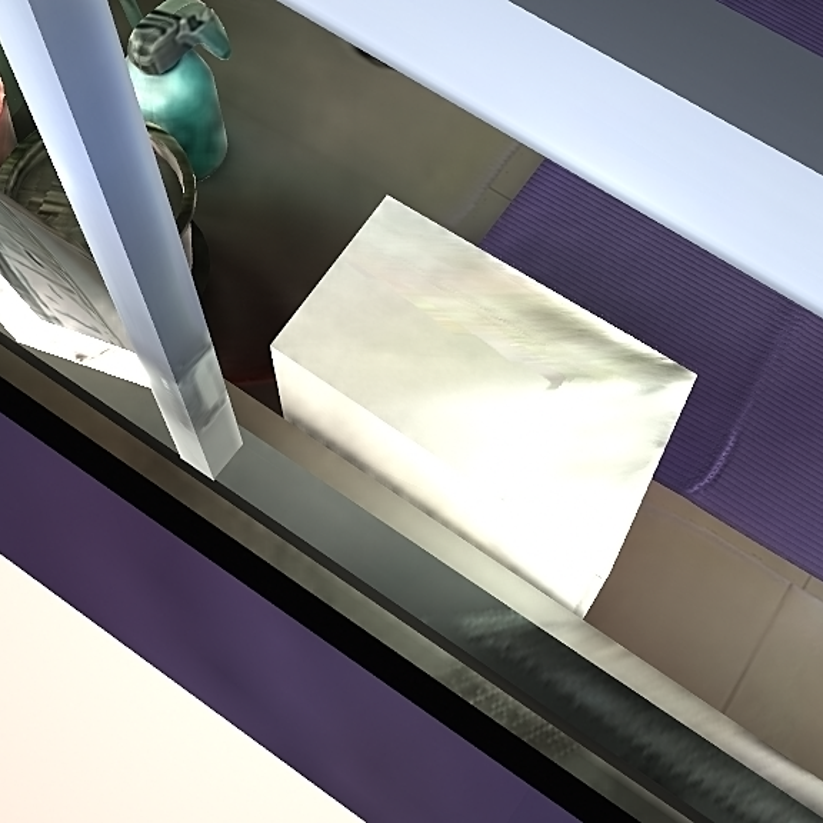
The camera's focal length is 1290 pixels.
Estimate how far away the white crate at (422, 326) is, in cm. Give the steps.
Physical size ~ 39.9 cm
Edges: (304, 302), (642, 498)
Size in the image = sqrt((642 - 304)**2 + (498 - 302)**2) = 391 px
Distance from the camera = focal length * physical size / size in the image = 1290 * 39.9 / 391 = 131.6 cm
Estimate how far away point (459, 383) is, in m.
1.300
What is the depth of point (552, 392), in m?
1.299
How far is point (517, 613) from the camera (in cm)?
131.5
